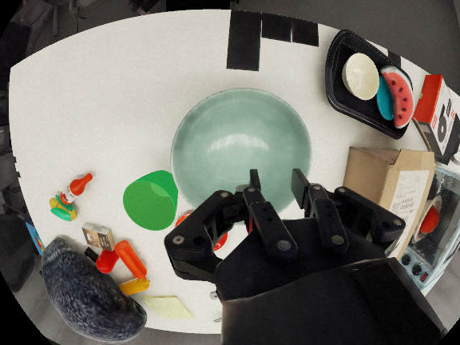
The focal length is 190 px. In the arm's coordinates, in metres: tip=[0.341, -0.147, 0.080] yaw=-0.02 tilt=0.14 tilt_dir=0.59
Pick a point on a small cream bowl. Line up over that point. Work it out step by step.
Small cream bowl: at (364, 77)
Spot straight below the gripper: (253, 149)
Gap right in the picture ≈ 0.213 m
Gap up in the picture ≈ 0.134 m
Picture right, in the arm's axes = (cos(yaw), sin(yaw)) = (cos(-0.02), sin(-0.02)) = (1.000, -0.020)
Picture up, in the arm's axes = (-sin(yaw), cos(yaw)) = (0.020, 1.000)
Move = gap right × picture right + gap up × picture up = 0.213 × (1.000, -0.020) + 0.134 × (0.020, 1.000) = (0.216, 0.130) m
New position = tip + move = (0.341, -0.147) + (0.216, 0.130) = (0.557, -0.017) m
Distance to move = √(0.216² + 0.130²) = 0.252 m
Lined up to begin with (within 0.02 m)? 0.252 ≥ 0.02, so no
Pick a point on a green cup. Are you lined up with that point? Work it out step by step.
Green cup: at (144, 194)
Spot straight below the gripper: (253, 149)
Gap right in the picture ≈ -0.177 m
Gap up in the picture ≈ -0.066 m
Picture right, in the arm's axes = (cos(yaw), sin(yaw)) = (cos(-0.02), sin(-0.02)) = (1.000, -0.020)
Picture up, in the arm's axes = (-sin(yaw), cos(yaw)) = (0.020, 1.000)
Move = gap right × picture right + gap up × picture up = -0.177 × (1.000, -0.020) + (-0.066) × (0.020, 1.000) = (-0.178, -0.062) m
New position = tip + move = (0.341, -0.147) + (-0.178, -0.062) = (0.163, -0.209) m
Distance to move = √((-0.178)² + (-0.062)²) = 0.188 m
Lined up (within 0.02 m)? 0.188 ≥ 0.02, so no
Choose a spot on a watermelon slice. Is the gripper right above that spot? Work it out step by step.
Watermelon slice: at (394, 75)
Spot straight below the gripper: (253, 149)
Gap right in the picture ≈ 0.261 m
Gap up in the picture ≈ 0.144 m
Picture right, in the arm's axes = (cos(yaw), sin(yaw)) = (cos(-0.02), sin(-0.02)) = (1.000, -0.020)
Picture up, in the arm's axes = (-sin(yaw), cos(yaw)) = (0.020, 1.000)
Move = gap right × picture right + gap up × picture up = 0.261 × (1.000, -0.020) + 0.144 × (0.020, 1.000) = (0.264, 0.139) m
New position = tip + move = (0.341, -0.147) + (0.264, 0.139) = (0.605, -0.008) m
Distance to move = √(0.264² + 0.139²) = 0.298 m
Lined up (within 0.02 m)? 0.298 ≥ 0.02, so no
